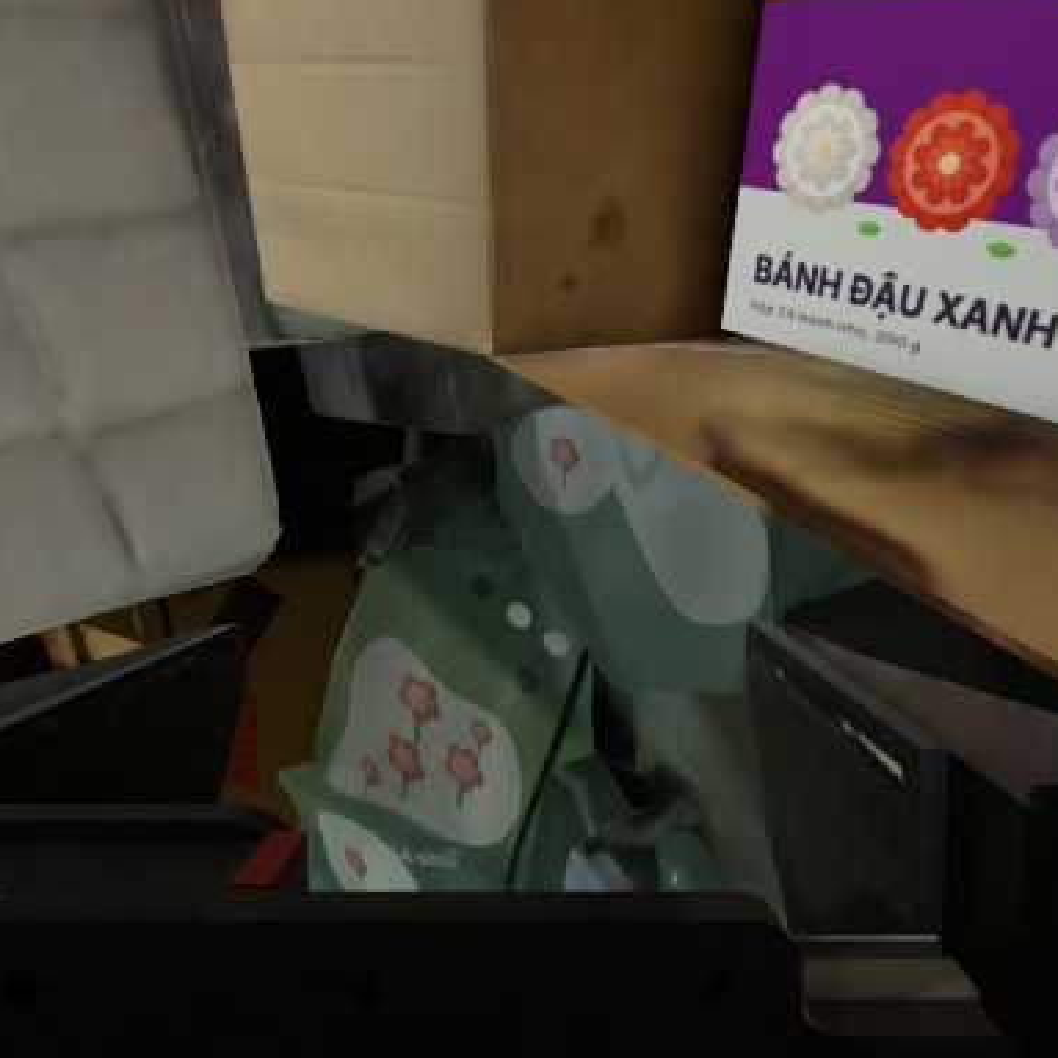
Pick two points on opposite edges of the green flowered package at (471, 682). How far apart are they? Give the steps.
True size ≈ 27.2 cm
Edge pixels: (351, 613), (593, 752)
Size in the image = √((593 - 351)² + (752 - 613)²) = 279 px
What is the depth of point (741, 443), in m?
0.301
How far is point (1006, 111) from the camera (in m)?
0.283
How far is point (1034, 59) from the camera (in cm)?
27.3
